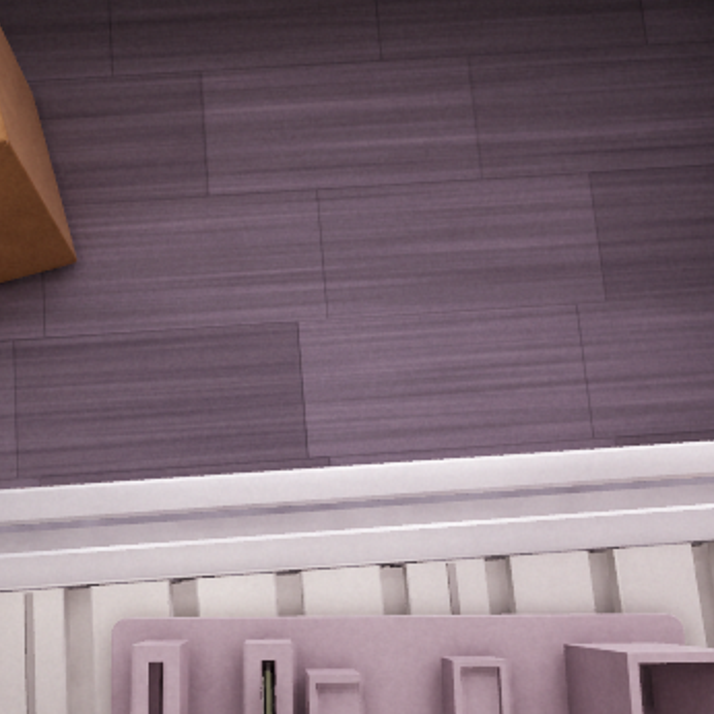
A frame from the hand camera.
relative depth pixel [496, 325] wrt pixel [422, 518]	94.5 cm
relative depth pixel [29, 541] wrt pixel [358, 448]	-85.0 cm
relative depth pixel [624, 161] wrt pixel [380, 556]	112.1 cm
